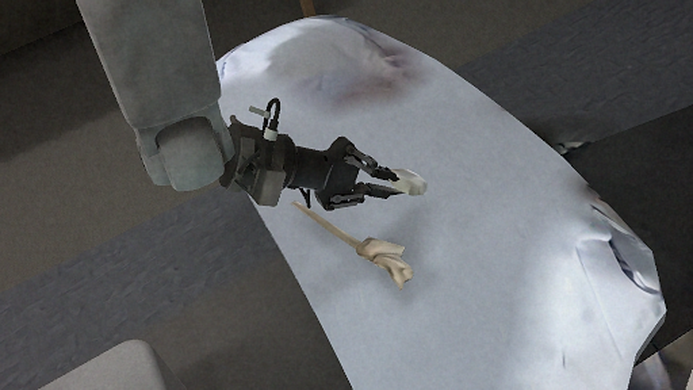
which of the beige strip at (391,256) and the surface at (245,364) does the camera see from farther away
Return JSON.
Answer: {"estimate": "surface at (245,364)"}
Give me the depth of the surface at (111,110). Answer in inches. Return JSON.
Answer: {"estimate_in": 94.9}
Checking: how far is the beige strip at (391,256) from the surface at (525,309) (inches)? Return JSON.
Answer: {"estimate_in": 7.0}
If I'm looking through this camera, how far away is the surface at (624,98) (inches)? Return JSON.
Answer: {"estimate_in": 71.7}
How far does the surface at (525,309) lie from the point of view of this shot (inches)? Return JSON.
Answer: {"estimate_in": 30.7}
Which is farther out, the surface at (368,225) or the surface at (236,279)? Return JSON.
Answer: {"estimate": "surface at (236,279)"}
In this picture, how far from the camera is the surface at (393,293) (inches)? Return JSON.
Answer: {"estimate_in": 32.9}
